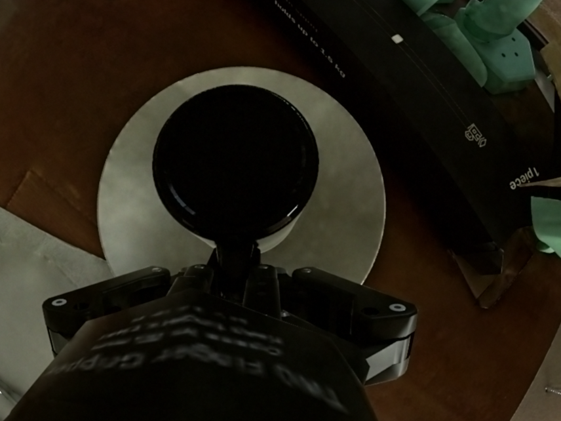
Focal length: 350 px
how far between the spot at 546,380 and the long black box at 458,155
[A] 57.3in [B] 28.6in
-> A
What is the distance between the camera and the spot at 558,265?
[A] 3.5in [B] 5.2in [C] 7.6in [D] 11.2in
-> D
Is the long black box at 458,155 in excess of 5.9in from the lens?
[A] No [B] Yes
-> B
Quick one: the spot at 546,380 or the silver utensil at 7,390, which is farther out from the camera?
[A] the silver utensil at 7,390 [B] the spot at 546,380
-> B
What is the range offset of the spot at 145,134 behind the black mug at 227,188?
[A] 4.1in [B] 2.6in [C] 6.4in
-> A
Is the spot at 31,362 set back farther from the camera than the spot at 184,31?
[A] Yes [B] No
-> B
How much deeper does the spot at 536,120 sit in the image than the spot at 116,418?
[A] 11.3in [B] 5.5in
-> A
